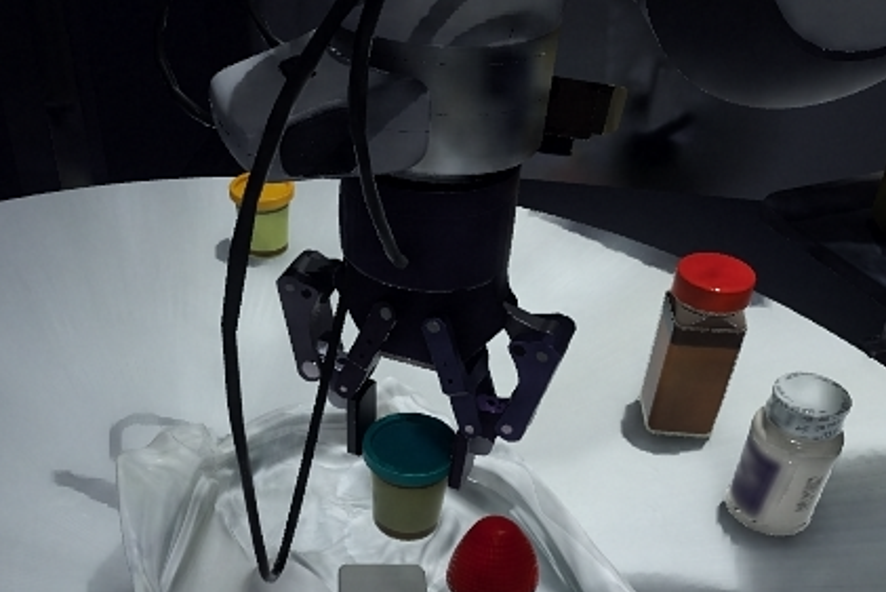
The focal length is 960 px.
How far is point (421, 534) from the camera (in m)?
0.517
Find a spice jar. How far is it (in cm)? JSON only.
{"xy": [695, 382], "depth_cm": 57.6}
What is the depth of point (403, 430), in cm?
51.1
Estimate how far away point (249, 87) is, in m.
0.356
